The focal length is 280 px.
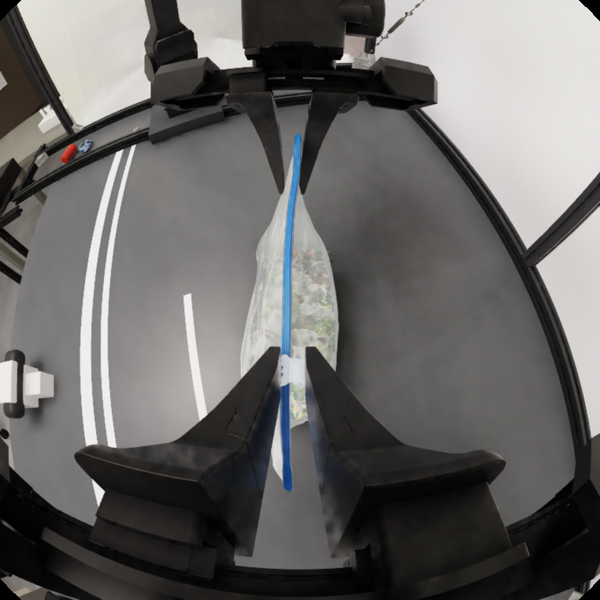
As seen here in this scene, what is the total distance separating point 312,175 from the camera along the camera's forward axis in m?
0.36

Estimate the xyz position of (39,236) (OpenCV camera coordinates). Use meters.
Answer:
(-0.467, -0.114, 0.344)

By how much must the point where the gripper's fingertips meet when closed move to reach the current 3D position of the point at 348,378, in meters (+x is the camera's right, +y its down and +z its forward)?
(0.049, 0.051, 0.145)

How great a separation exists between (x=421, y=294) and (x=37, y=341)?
1.637ft

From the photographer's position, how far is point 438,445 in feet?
0.74

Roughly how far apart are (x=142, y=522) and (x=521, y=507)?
0.37m

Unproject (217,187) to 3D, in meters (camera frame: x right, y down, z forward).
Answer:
(-0.113, -0.153, 0.354)

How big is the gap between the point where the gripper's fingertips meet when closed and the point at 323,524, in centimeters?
20.4

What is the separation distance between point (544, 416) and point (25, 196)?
1.00 m

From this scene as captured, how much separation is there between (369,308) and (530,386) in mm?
221

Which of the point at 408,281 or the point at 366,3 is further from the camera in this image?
the point at 408,281

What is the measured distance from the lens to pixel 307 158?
0.17 metres

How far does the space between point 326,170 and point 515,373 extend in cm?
35.4

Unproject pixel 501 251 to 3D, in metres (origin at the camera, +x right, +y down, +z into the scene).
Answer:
(0.273, -0.066, 0.310)

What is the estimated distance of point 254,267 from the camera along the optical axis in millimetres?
303

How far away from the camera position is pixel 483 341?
263 millimetres

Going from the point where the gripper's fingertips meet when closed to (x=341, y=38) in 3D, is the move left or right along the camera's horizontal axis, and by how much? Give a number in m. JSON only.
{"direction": "right", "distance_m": 0.022}

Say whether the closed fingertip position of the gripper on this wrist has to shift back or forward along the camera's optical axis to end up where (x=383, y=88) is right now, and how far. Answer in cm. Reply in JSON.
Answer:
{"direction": "forward", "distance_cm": 4.1}

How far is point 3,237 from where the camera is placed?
500 mm

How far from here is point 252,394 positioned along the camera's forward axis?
7.5cm

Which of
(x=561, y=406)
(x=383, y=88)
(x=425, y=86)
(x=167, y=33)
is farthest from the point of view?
(x=167, y=33)

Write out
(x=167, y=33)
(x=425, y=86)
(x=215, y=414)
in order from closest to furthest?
(x=215, y=414)
(x=425, y=86)
(x=167, y=33)

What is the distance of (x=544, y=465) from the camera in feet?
0.65

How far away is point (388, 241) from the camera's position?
314 mm

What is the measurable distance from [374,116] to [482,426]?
1.662 feet

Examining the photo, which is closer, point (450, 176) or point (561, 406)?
point (561, 406)

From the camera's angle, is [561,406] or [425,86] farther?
[561,406]
